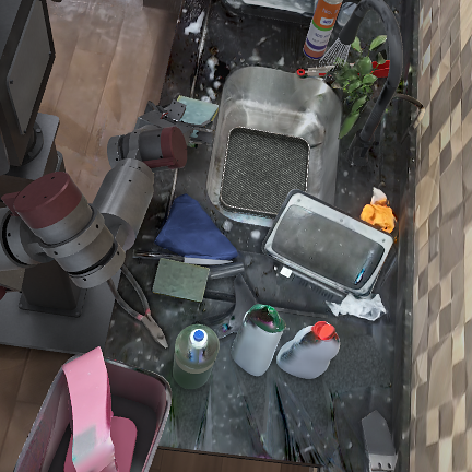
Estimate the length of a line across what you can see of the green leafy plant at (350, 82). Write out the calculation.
Physical span ≈ 12.4 cm
Edges: (326, 73), (373, 92)
Apparent span = √((373 − 326)² + (92 − 73)²) = 51 px
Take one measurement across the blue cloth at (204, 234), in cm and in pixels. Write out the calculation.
Physical span ≈ 16.4 cm
Edges: (168, 217), (237, 250)
Apparent span = √((237 − 168)² + (250 − 217)²) = 76 px
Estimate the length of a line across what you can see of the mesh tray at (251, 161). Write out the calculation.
Physical span ≈ 22.9 cm
Edges: (223, 167), (308, 180)
Apparent span = √((308 − 223)² + (180 − 167)²) = 86 px
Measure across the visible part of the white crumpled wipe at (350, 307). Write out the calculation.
Physical span ≈ 12.3 cm
Edges: (328, 307), (383, 307)
Apparent span = 383 − 328 = 55 px
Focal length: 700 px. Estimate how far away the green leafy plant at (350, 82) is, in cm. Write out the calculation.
Distance = focal length × physical span ÷ apparent span = 700 × 12.4 ÷ 51 = 170.2 cm
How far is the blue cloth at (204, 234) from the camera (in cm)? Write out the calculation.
Distance = focal length × physical span ÷ apparent span = 700 × 16.4 ÷ 76 = 151.1 cm
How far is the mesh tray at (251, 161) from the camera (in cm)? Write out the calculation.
Distance = focal length × physical span ÷ apparent span = 700 × 22.9 ÷ 86 = 186.4 cm
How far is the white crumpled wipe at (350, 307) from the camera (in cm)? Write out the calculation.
Distance = focal length × physical span ÷ apparent span = 700 × 12.3 ÷ 55 = 156.5 cm
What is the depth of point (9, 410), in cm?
215.2
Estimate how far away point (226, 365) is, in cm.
141.6
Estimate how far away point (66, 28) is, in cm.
278.6
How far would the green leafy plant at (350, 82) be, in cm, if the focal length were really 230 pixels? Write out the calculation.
Distance = focal length × physical span ÷ apparent span = 230 × 12.4 ÷ 51 = 55.9 cm
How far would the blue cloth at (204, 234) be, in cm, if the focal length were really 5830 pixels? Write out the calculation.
Distance = focal length × physical span ÷ apparent span = 5830 × 16.4 ÷ 76 = 1258.1 cm
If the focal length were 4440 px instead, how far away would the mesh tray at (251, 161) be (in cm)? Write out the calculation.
Distance = focal length × physical span ÷ apparent span = 4440 × 22.9 ÷ 86 = 1182.3 cm
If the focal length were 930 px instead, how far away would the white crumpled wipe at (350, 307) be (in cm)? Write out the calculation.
Distance = focal length × physical span ÷ apparent span = 930 × 12.3 ÷ 55 = 208.0 cm
